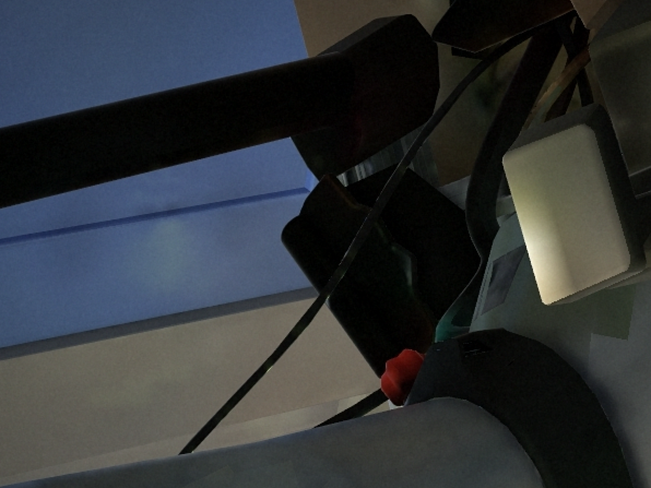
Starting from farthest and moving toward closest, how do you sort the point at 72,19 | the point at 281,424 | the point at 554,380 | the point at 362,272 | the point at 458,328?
the point at 281,424, the point at 72,19, the point at 362,272, the point at 458,328, the point at 554,380

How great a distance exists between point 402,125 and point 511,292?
247 mm

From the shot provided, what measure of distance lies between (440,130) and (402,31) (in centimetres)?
5.9

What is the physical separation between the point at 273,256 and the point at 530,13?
4.463ft

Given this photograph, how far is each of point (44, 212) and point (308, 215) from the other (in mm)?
1063

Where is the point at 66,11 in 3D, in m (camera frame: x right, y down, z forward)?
(-0.222, -0.199, 2.174)

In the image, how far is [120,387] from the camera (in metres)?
2.370

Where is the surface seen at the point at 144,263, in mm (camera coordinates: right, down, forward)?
(-167, 18, 2339)

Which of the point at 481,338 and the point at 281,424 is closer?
the point at 481,338

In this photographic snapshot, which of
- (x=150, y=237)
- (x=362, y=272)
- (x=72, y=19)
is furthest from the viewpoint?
(x=150, y=237)

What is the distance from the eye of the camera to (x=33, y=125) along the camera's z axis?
1.124 meters

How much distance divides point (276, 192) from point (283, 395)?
0.717 feet

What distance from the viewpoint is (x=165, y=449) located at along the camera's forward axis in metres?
2.471

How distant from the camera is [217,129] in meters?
1.168

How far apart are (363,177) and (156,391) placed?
3.909 ft

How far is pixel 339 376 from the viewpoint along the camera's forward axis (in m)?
2.535

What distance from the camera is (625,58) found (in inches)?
24.13

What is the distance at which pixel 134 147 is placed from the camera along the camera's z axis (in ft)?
3.748

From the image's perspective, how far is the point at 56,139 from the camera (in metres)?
1.121

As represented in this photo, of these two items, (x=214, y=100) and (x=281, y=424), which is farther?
(x=281, y=424)

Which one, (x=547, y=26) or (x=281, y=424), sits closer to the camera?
(x=547, y=26)

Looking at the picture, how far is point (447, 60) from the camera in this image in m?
1.230

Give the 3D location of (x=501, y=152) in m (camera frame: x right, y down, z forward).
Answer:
(0.079, -0.041, 1.140)
